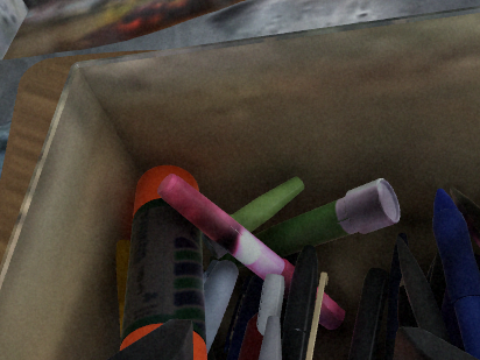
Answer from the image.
**Question:** Which lies nearer to the arm's fingertips, the surface at (x=131, y=161) or the pens near (x=378, y=212)?
a: the surface at (x=131, y=161)
b: the pens near (x=378, y=212)
**Answer:** b

**Question:** Tell me the distance from the viewpoint to the pink highlighter near (x=195, y=207).
a: 26.9 inches
b: 7.7 inches
c: 4.2 inches
d: 14.4 inches
**Answer:** b

**Question:** Work out where to send the fingers, relative to themselves, to reach the surface at (x=62, y=153).
a: left 2.8 inches; up 0.8 inches; forward 3.4 inches
b: left 2.8 inches; down 0.8 inches; forward 3.4 inches
c: right 2.8 inches; up 0.8 inches; forward 3.4 inches
d: right 2.8 inches; down 0.8 inches; forward 3.4 inches
**Answer:** a

**Question:** Compute the x-y correction (end-effector frame, no approach) needed to point the gripper at the pink highlighter near (x=195, y=207).
a: left 1.1 inches; up 0.1 inches
b: right 1.1 inches; up 0.1 inches
**Answer:** a

**Question:** Find the left/right offset of the surface at (x=422, y=89) relative to the tips of the gripper.
a: left 1.9 inches
b: right 1.9 inches
**Answer:** b

**Question:** How far must the jaws travel forward to reach the level of the surface at (x=422, y=89)?
a: 9.0 inches
b: 1.9 inches
c: 4.2 inches
**Answer:** c

